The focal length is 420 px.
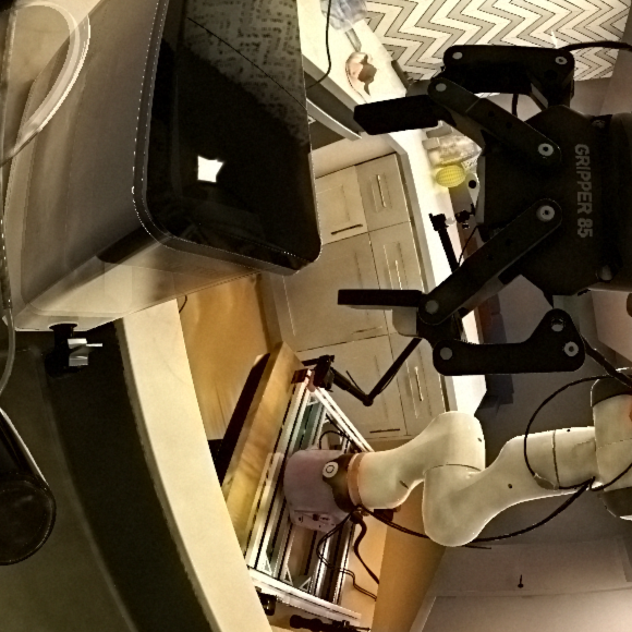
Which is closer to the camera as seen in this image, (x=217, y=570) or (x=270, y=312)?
(x=217, y=570)

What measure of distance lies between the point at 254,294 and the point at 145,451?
1765mm

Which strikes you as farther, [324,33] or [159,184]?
[324,33]

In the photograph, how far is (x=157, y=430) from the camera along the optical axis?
1.382ft

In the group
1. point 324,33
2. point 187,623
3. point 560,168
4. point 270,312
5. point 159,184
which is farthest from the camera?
point 270,312

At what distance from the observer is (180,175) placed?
6.55 inches

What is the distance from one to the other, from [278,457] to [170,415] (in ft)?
1.405

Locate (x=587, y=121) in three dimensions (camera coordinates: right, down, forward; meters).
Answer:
(0.103, -0.084, 0.131)

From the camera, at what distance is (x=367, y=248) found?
182.5cm

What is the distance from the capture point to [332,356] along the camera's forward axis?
1.007 m

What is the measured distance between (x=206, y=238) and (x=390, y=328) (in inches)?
64.89

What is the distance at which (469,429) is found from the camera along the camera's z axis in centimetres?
68.3

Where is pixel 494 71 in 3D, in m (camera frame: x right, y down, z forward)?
(0.079, -0.122, 0.167)

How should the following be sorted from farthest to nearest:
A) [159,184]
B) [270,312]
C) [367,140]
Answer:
1. [270,312]
2. [367,140]
3. [159,184]

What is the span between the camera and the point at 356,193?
1837 millimetres

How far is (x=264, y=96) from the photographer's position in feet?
0.767

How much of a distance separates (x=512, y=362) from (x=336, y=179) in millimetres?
1862

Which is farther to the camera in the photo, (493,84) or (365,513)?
(365,513)

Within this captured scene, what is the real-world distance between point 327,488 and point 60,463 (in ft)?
1.588

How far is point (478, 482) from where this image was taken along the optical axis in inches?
23.12

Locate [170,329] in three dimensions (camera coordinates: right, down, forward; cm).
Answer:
(-17.0, 1.2, 47.2)

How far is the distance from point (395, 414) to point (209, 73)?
174.8 cm

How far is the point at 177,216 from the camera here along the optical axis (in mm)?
167
